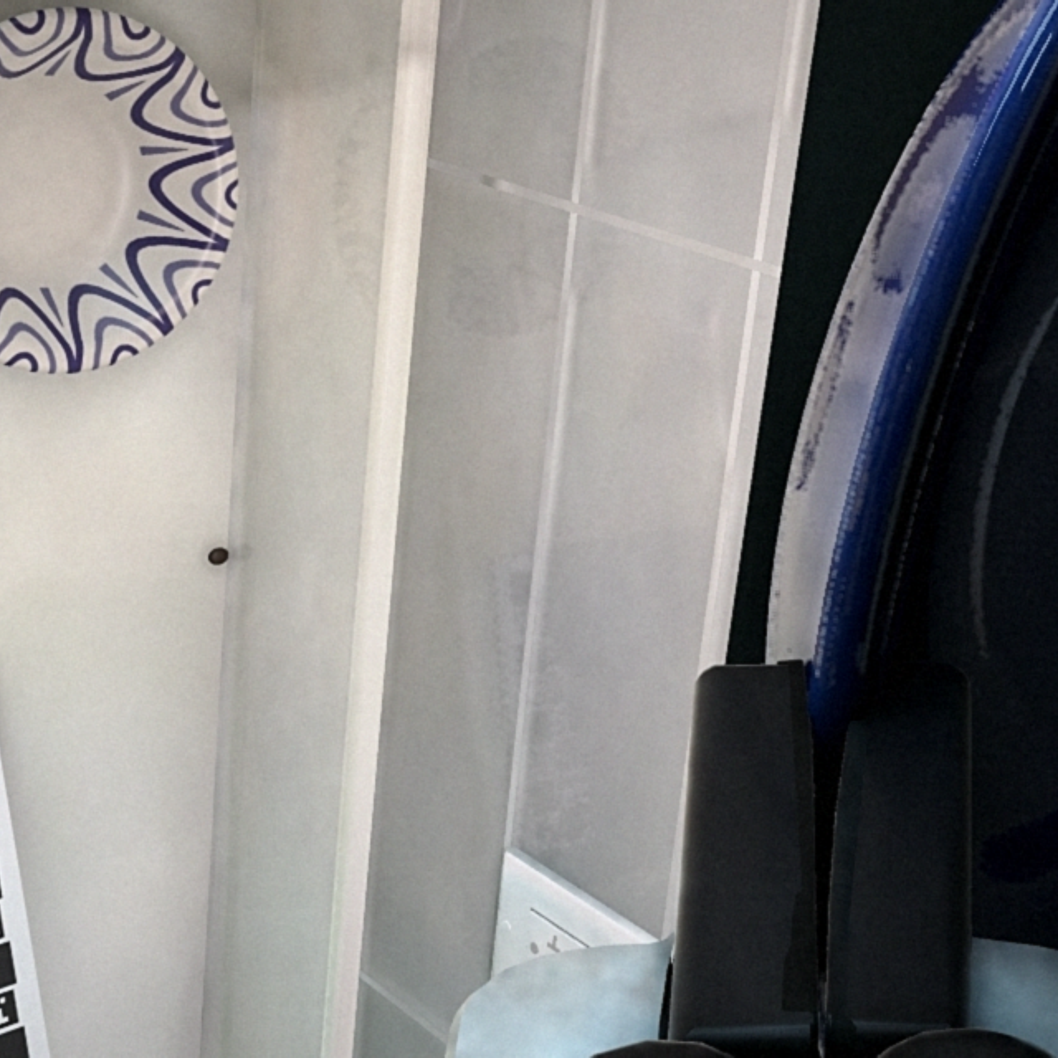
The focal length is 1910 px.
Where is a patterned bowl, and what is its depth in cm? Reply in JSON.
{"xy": [28, 240], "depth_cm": 82.1}
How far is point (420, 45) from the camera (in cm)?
80.9
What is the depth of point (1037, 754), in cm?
17.9
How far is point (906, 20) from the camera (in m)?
0.23
